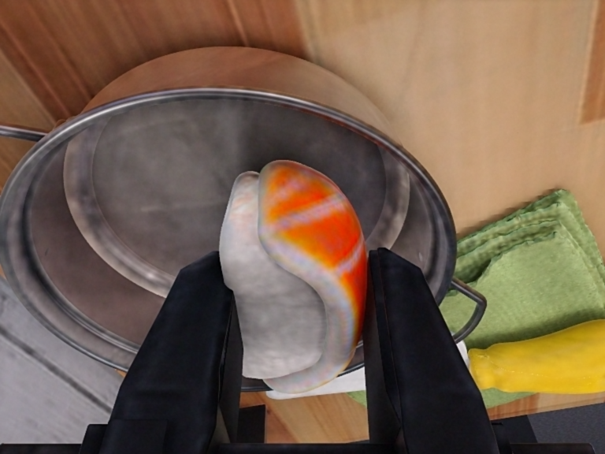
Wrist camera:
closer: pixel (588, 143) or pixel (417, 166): Pixel (417, 166).
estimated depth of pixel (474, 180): 12.7 cm.
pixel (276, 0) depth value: 9.3 cm.
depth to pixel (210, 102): 10.6 cm.
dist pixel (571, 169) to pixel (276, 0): 8.9 cm.
